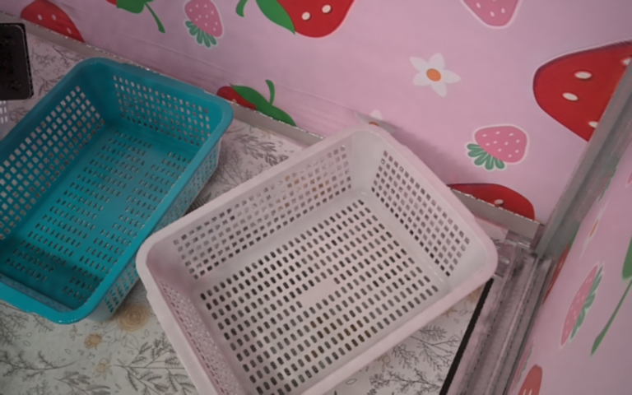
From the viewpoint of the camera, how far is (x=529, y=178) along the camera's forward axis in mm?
769

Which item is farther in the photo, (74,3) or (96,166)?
(74,3)

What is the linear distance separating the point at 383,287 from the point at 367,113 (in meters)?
0.244

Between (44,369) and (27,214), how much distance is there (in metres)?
0.229

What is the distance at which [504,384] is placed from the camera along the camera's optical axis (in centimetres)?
73.4

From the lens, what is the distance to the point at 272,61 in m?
0.849

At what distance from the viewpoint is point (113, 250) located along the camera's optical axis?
809 millimetres

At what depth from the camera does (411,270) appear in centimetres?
76.5

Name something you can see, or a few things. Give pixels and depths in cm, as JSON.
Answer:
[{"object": "white plastic basket", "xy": [154, 262], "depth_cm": 69.4}, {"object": "teal plastic basket", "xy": [92, 73], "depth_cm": 87.4}]

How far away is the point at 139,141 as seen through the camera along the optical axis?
2.994 feet

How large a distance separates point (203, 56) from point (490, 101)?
1.479ft

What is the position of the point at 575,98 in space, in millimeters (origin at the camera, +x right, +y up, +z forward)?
(277, 106, 639)

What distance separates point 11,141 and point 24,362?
0.287m

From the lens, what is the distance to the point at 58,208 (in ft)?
2.795

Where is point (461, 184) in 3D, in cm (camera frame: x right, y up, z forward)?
(20.5, 1.8, 84.5)

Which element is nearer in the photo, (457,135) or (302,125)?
(457,135)

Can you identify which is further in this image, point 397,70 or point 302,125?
point 302,125

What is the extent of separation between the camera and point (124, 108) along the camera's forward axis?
2.970 ft
